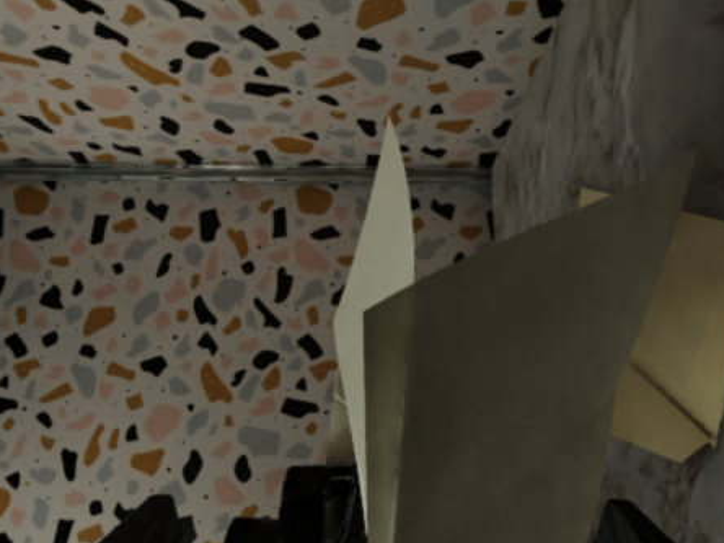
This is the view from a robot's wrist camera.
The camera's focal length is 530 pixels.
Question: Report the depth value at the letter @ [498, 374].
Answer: 121 mm.

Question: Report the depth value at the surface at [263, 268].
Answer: 909 mm.

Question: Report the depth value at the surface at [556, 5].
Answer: 543 mm.

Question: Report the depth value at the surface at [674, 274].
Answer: 292 mm.

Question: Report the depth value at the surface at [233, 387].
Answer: 872 mm.

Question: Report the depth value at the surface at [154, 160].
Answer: 915 mm.

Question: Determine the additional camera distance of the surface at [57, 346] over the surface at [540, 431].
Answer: 752 mm.

